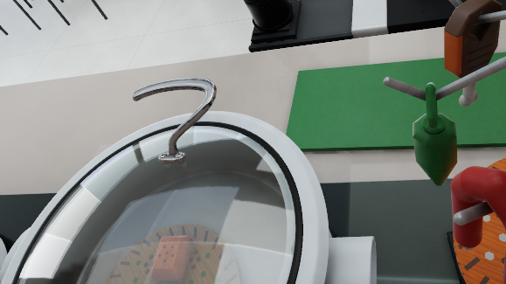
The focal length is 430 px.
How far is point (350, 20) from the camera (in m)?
0.844
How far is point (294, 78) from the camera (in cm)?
68.2
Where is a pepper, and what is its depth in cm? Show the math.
Location: (440, 152)
Edges: (412, 134), (455, 134)
Size in the image = 455 − 412 = 43 px
Real size ≈ 2.4 cm
Depth = focal length × real size ÷ size in the image = 430 × 2.4 ÷ 43 = 24.0 cm
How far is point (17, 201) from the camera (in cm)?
67.4
